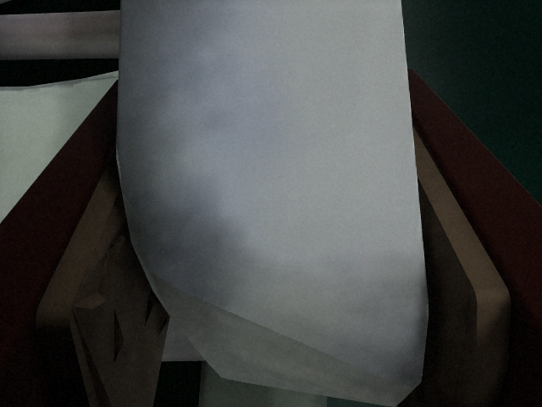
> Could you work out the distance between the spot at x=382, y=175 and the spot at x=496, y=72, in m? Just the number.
0.201
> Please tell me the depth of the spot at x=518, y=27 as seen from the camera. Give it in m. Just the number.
0.225
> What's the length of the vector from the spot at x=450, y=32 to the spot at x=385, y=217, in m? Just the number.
0.203
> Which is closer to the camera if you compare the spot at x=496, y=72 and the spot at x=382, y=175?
spot at x=382, y=175
